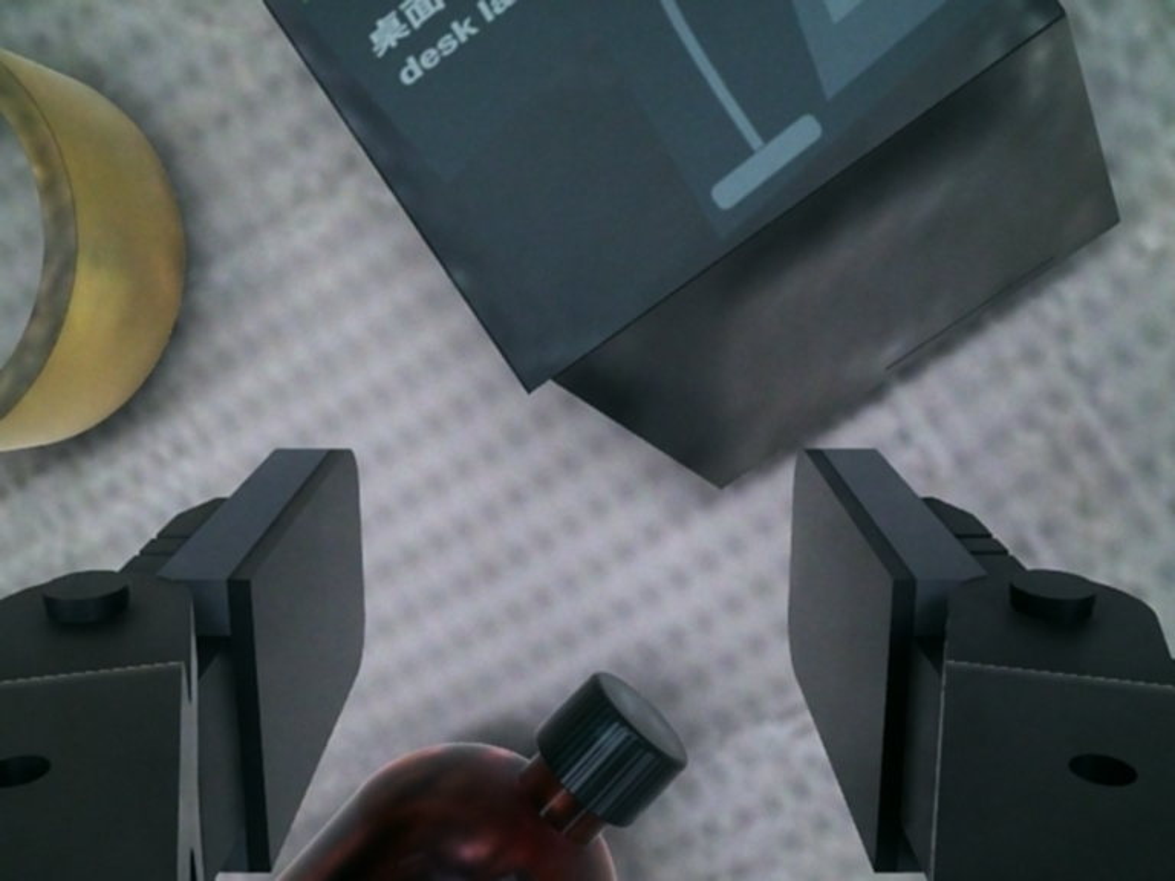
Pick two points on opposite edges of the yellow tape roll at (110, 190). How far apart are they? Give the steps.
Actual span ≈ 7.5 cm
Edges: (92, 88), (92, 426)
Span in the image = 426 - 88 = 338 px
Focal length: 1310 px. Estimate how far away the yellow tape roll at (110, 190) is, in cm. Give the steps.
Depth = focal length · actual span / span in the image = 1310 · 7.5 / 338 = 29.1 cm
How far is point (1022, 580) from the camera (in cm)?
7.9
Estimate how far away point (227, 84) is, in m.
0.302
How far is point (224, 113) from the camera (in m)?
0.302
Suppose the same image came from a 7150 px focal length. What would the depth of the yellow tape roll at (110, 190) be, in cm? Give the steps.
Depth = focal length · actual span / span in the image = 7150 · 7.5 / 338 = 158.7 cm
